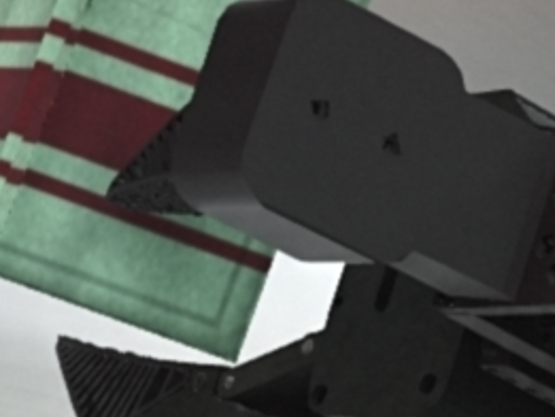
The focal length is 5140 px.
Depth of point (175, 39) from the viewer (millimeters)? Answer: roughly 1302 millimetres
From where this photo was taken, how far away is point (519, 381) (millimeters)? Answer: roughly 1125 millimetres
Estimate the distance from the camera to point (549, 160). Report lengths in millimeters. Answer: roughly 1082 millimetres
